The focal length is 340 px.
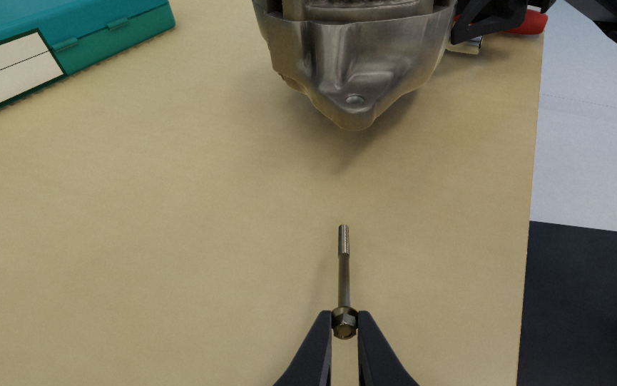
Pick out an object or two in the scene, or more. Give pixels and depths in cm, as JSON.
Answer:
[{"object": "long dark bolt", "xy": [340, 315], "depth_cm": 10.1}, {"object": "grey alternator", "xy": [368, 68], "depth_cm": 19.9}, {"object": "teal container", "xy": [0, 36], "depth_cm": 30.8}]

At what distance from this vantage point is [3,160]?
26.6 centimetres

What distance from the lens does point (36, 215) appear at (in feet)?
0.725

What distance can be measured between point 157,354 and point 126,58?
34.5cm

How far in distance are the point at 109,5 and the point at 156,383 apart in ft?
1.259

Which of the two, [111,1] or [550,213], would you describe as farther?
[550,213]

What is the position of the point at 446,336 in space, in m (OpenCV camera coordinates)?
(0.062, 0.064, 0.142)

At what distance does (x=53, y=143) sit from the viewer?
0.911 feet

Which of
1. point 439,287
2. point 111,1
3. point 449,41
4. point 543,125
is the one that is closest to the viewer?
point 439,287

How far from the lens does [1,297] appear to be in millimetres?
180

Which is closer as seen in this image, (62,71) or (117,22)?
(62,71)

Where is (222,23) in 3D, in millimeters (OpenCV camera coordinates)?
(-107, -217, 451)

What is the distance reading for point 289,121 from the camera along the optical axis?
0.275 m

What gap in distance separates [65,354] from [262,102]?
8.67 inches

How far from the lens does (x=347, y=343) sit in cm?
14.5

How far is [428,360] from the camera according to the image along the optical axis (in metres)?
0.136

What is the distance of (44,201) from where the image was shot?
23.0 cm

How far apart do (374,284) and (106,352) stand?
4.94 inches
